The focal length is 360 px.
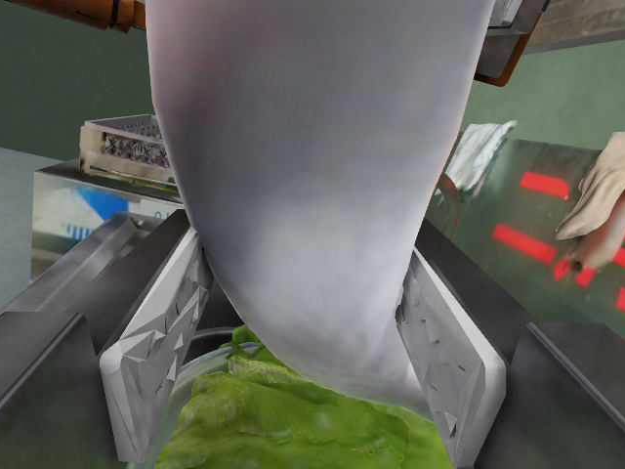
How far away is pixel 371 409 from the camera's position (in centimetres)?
27.0

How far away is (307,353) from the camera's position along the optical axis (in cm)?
6.5

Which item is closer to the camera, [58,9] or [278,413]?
[278,413]

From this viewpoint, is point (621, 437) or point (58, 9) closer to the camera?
point (621, 437)

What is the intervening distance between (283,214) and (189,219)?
0.071 feet

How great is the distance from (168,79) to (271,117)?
0.053 ft

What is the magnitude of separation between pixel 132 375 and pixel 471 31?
1.91 inches

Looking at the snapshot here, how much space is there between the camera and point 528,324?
3.3 centimetres

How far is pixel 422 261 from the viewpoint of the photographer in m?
0.054

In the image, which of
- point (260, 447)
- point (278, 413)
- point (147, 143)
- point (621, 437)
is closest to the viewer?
point (621, 437)

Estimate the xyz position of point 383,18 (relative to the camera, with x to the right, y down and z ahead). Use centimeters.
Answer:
(0.7, -2.1, 3.5)

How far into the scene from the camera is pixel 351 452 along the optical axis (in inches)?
9.07

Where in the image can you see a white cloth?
(475,146)

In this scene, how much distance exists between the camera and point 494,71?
0.148 m

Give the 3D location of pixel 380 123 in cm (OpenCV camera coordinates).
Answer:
(0.7, -1.2, 4.0)

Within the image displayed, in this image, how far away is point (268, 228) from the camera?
0.162 feet

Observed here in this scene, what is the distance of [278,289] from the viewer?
0.184ft
